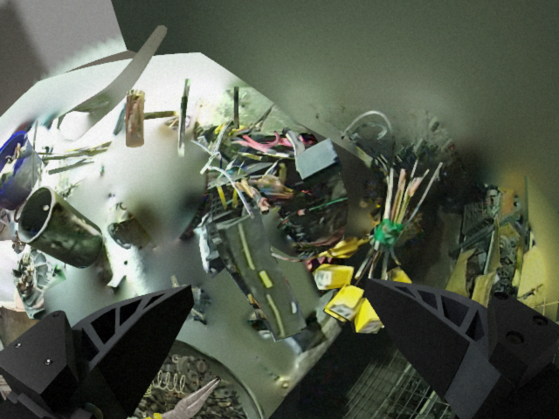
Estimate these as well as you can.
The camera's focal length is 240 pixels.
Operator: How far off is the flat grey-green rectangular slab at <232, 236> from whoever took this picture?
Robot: 0.243 metres, roughly.
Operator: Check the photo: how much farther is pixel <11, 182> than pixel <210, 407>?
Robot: Pixel <11, 182> is 0.082 metres farther back.
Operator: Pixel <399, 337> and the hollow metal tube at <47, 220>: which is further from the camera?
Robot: The hollow metal tube at <47, 220>, I'd say.
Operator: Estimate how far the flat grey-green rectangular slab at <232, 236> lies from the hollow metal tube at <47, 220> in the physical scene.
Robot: Estimated: 0.255 metres.
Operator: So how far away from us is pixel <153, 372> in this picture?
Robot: Somewhere near 0.066 metres.
